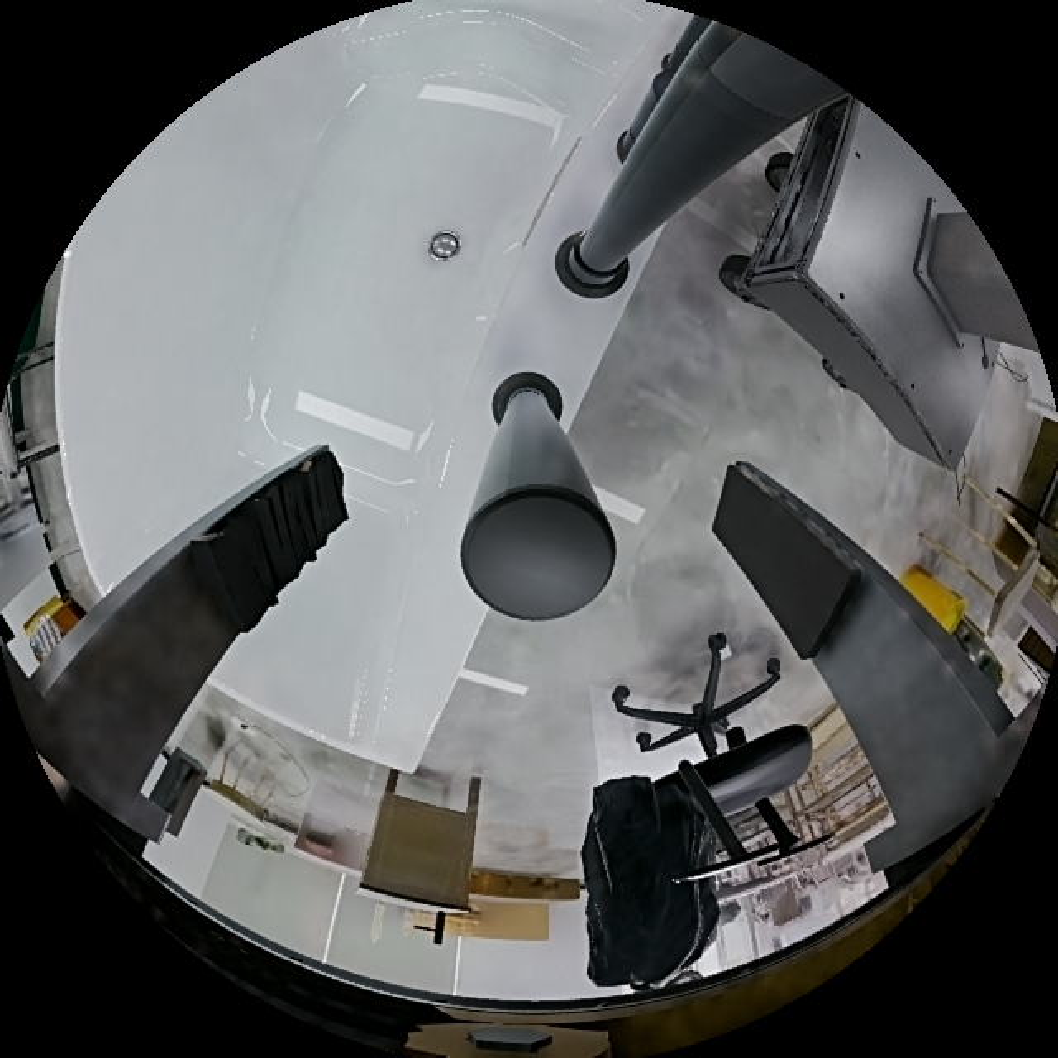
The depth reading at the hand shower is 65mm.
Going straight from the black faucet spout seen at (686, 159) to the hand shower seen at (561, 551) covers 90mm.
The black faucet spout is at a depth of 47mm.
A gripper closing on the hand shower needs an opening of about 27mm.
